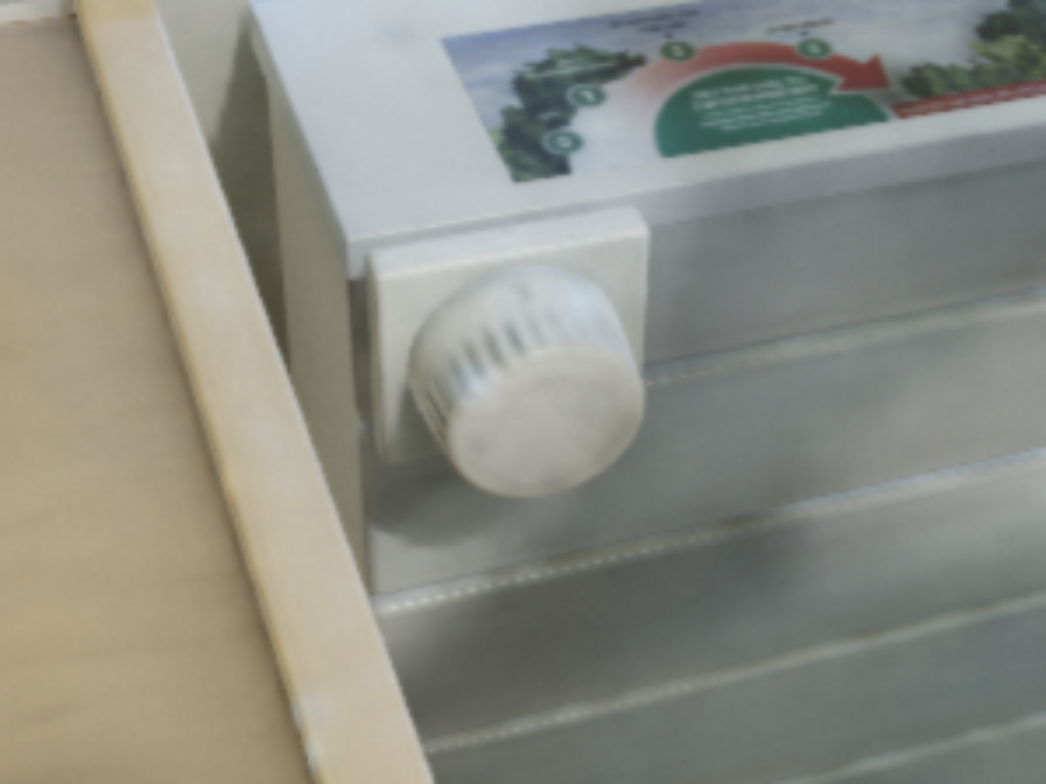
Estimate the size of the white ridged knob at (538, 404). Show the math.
Actual size ≈ 6.6 cm
Opposite edges: (476, 280), (579, 486)
Apparent size = sqrt((579 - 476)^2 + (486 - 280)^2) = 230 px
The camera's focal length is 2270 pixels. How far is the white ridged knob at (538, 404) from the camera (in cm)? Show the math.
Distance = focal length * actual size / apparent size = 2270 * 6.6 / 230 = 65.1 cm
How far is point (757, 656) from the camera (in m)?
0.80
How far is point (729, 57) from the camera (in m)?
0.70
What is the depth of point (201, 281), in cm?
46.0
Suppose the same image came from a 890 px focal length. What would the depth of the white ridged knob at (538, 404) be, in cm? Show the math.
Distance = focal length * actual size / apparent size = 890 * 6.6 / 230 = 25.5 cm
